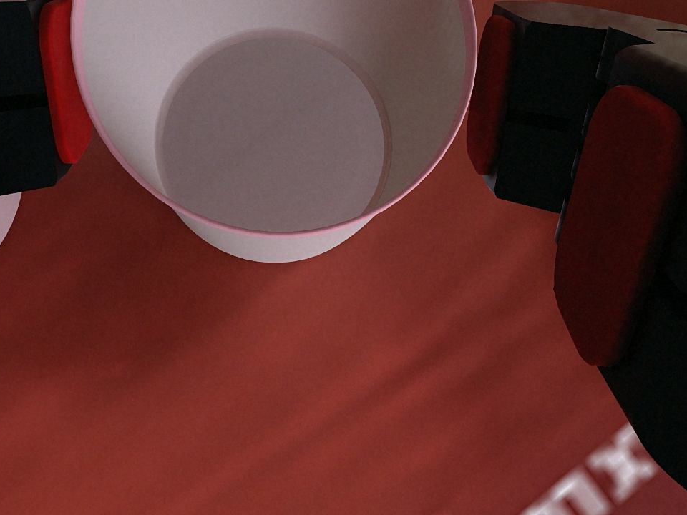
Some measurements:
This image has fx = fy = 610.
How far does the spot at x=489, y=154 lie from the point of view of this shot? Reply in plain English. The spot at x=489, y=154 sits 5.5 inches from the camera.
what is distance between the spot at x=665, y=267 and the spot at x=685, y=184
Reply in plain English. As the crow flies, the spot at x=665, y=267 to the spot at x=685, y=184 is 0.4 inches.
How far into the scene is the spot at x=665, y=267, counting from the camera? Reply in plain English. Seen from the camera, the spot at x=665, y=267 lies at a depth of 2.7 inches.
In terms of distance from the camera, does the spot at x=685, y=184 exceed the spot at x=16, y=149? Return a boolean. False
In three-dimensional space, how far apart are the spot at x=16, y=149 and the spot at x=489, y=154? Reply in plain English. The direct distance between the spot at x=16, y=149 and the spot at x=489, y=154 works out to 4.0 inches.
